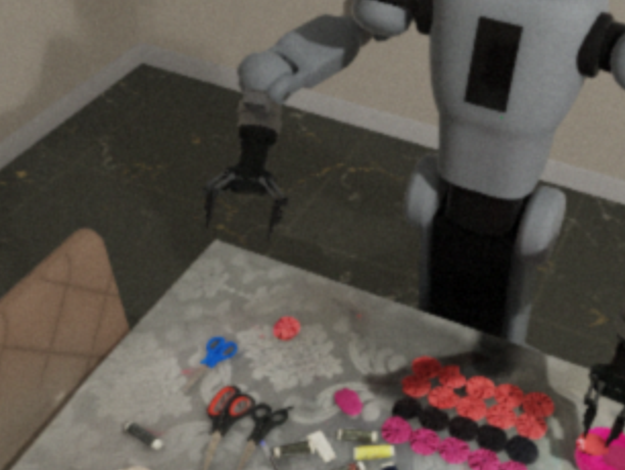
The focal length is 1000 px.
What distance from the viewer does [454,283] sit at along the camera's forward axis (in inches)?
74.67

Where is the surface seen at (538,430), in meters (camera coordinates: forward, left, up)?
(1.583, -0.357, -0.308)

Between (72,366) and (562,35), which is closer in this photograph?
(562,35)

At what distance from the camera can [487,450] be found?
155.2 centimetres

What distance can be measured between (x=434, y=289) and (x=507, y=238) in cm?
23.0

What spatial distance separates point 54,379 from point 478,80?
2.703ft

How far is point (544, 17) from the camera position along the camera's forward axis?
1470 mm

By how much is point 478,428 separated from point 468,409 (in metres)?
0.04

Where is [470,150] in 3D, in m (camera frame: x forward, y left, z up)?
(1.649, -0.263, 0.141)

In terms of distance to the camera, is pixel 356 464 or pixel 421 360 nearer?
pixel 356 464

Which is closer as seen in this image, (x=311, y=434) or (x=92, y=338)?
(x=311, y=434)

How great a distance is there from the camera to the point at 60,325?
5.324 ft

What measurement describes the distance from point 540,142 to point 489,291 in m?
0.36

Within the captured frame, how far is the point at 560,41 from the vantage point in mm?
1481

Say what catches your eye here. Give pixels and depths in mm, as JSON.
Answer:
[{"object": "magenta container", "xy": [599, 466], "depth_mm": 1536}]

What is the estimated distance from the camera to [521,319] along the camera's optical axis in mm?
1962

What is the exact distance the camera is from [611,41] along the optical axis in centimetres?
149.9

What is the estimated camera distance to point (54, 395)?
1.64 m
